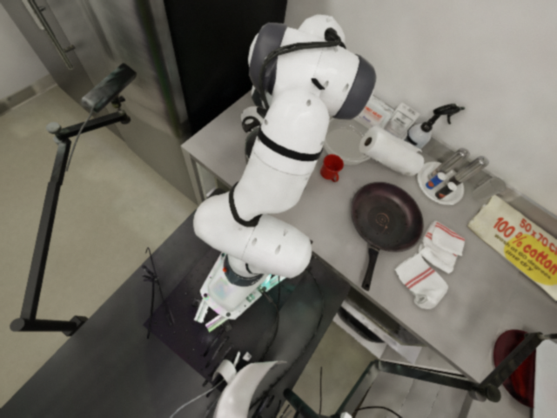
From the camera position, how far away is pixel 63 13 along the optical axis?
1.183 metres

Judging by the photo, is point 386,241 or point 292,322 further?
point 386,241

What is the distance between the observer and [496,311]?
3.699ft

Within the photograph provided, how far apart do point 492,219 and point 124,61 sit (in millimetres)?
1712

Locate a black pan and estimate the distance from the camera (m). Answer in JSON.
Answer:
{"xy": [379, 210], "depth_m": 1.239}

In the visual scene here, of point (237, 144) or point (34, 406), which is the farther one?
point (237, 144)

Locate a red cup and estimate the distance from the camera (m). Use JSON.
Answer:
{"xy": [331, 166], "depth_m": 1.301}

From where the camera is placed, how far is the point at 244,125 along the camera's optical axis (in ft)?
3.929

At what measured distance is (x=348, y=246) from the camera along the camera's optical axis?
115.5 centimetres

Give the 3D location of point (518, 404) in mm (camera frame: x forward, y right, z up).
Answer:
(999, 846, -690)

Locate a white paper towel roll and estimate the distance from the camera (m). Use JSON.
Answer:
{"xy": [392, 156], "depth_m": 1.199}

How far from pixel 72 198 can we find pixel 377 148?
6.756 feet

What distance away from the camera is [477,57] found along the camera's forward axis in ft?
3.348

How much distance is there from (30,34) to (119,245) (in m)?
1.413

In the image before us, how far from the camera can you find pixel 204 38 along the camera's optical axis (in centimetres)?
106.2

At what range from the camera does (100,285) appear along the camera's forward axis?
1808 mm

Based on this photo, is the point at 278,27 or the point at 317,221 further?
the point at 317,221

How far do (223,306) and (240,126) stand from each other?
841 millimetres

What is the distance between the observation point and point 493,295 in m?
1.153

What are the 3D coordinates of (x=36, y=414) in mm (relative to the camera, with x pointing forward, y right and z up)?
(727, -623, -529)
